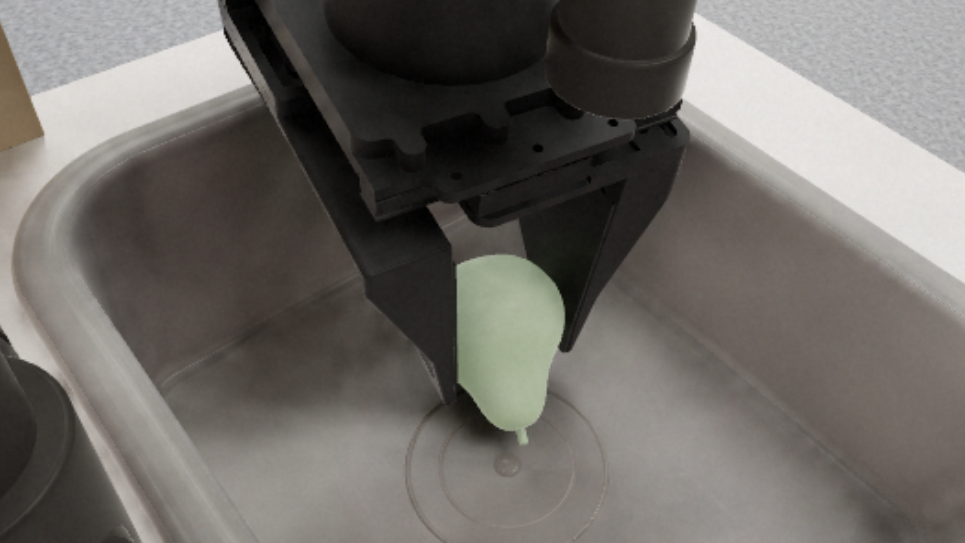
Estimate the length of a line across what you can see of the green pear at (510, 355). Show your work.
Actual size ≈ 4.9 cm
Endpoints: (510, 254), (510, 430)
Size in pixels = 430 - 254 = 176 px
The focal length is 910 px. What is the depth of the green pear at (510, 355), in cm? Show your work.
Distance = focal length * actual size / size in pixels = 910 * 4.9 / 176 = 25.3 cm
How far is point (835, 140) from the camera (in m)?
0.280
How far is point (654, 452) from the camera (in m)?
0.269
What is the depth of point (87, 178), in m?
0.232
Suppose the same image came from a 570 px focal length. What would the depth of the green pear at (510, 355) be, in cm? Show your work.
Distance = focal length * actual size / size in pixels = 570 * 4.9 / 176 = 15.9 cm
